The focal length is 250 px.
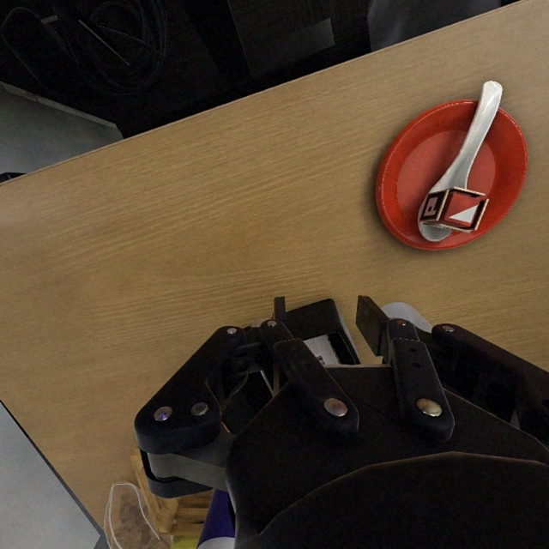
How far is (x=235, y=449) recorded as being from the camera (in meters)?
0.064

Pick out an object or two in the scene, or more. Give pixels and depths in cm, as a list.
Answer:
- white spoon (452, 177): 24.0 cm

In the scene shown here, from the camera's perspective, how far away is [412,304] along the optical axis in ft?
0.976

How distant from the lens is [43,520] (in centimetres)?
45.8

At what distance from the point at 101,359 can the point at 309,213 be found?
1.139ft

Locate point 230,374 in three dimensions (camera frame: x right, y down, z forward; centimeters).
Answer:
(-2.1, 4.7, 11.7)

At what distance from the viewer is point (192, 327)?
32.4cm

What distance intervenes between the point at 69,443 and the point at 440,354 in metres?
0.563

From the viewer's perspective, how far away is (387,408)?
0.074 meters

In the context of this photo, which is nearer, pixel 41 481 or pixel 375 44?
pixel 41 481

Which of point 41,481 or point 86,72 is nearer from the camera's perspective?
point 41,481

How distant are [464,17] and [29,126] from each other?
851 millimetres

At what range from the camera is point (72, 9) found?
0.289 metres

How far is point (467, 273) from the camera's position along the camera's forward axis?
0.281 meters

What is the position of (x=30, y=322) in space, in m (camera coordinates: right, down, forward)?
(-0.330, 0.066, 0.336)

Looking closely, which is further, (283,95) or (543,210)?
(543,210)

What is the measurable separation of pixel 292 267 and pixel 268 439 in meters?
0.232

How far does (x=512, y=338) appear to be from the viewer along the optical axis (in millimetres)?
305
